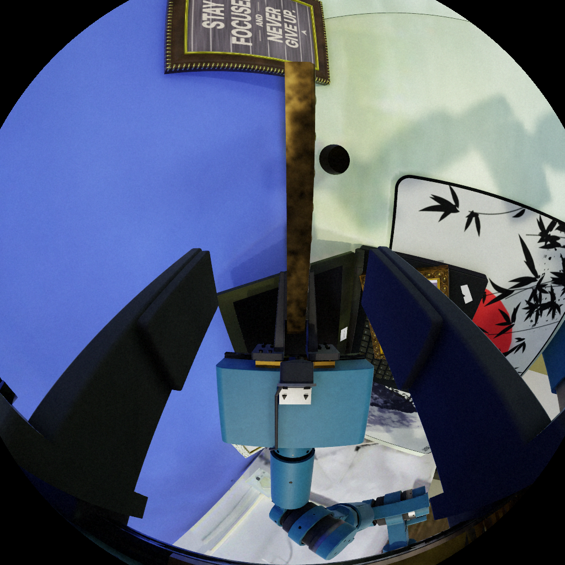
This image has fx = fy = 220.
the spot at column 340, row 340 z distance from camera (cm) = 44
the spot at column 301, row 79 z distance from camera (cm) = 7
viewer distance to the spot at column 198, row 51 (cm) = 14
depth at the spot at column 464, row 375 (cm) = 3
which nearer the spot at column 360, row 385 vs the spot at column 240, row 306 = spot at column 360, row 385
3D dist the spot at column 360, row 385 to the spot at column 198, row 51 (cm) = 39
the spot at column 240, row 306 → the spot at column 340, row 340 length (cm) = 25
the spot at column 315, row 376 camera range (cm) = 17
